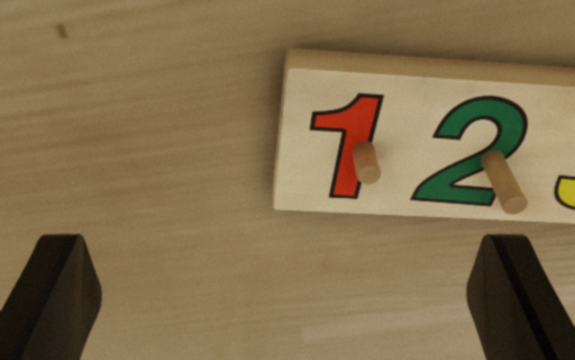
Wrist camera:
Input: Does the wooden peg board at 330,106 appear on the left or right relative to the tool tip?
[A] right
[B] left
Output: [A]
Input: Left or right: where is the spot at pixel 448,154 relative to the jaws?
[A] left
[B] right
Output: [B]
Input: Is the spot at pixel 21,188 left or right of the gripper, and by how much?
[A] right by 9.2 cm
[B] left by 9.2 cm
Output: [B]
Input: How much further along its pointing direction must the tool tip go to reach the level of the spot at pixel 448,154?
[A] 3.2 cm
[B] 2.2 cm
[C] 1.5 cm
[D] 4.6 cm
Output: [D]
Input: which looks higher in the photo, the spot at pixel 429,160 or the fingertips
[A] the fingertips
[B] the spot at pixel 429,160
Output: [B]
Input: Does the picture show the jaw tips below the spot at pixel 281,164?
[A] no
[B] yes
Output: [B]
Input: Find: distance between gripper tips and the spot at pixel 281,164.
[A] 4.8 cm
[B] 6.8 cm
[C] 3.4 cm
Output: [A]
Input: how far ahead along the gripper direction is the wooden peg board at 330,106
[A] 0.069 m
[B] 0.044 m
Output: [B]
